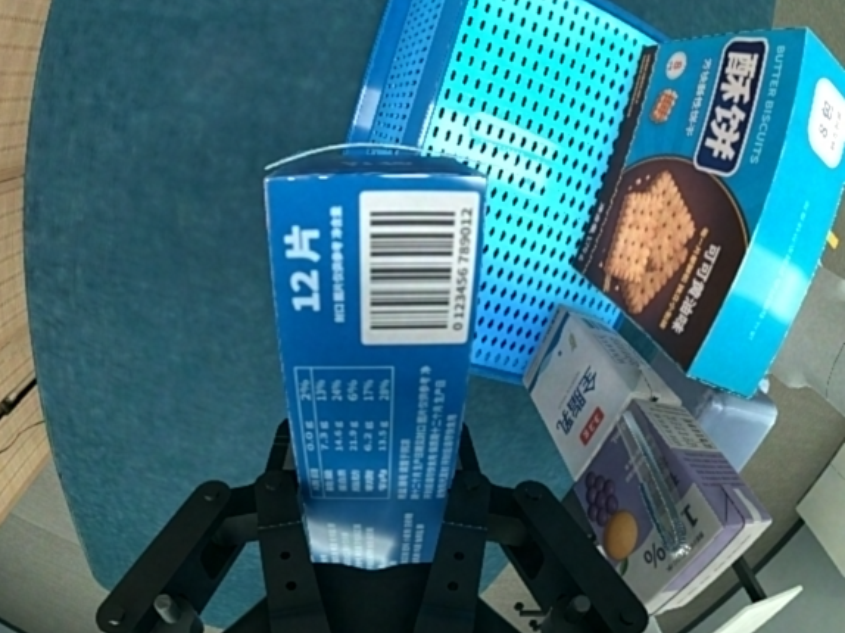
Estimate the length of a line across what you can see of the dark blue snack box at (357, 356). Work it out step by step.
Actual size ≈ 4.7 cm
Edges: (279, 356), (470, 356)
Size in the image = 470 - 279 = 191 px
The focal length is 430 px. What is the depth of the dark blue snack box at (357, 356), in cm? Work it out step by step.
Depth = focal length · actual size / size in the image = 430 · 4.7 / 191 = 10.6 cm
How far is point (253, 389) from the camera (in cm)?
43.2
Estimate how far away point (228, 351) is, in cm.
41.3
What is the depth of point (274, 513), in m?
0.110
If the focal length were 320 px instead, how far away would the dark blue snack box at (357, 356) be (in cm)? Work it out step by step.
Depth = focal length · actual size / size in the image = 320 · 4.7 / 191 = 7.9 cm
